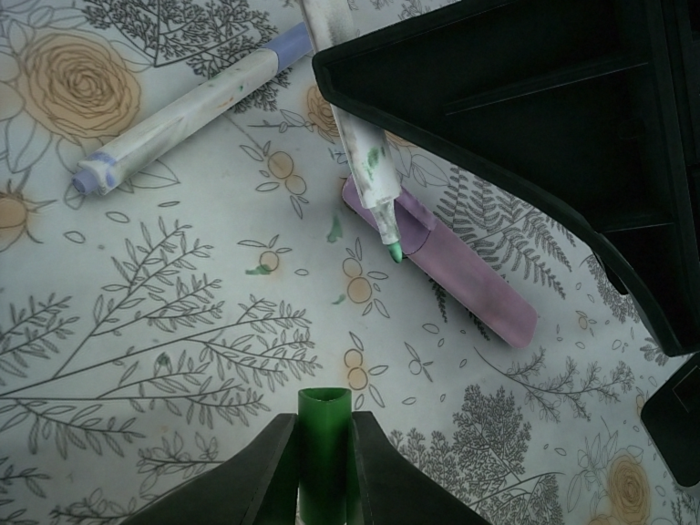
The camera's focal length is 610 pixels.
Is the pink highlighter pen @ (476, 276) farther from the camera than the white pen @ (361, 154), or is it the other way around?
The pink highlighter pen.

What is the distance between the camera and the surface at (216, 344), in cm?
About 21.1 cm.

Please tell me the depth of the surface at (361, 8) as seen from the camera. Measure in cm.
About 30.1 cm.

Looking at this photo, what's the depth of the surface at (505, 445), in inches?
About 11.1 in.

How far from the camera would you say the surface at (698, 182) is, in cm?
About 14.2 cm.

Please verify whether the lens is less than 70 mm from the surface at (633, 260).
No.

